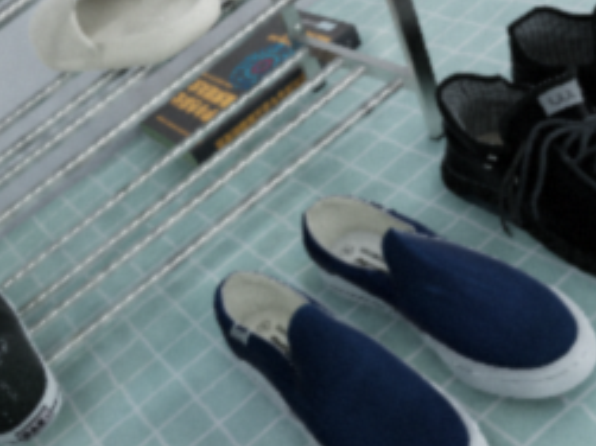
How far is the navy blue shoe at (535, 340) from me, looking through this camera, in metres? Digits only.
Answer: 0.524
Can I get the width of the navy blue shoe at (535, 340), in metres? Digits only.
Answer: 0.079
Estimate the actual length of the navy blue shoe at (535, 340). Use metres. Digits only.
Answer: 0.252
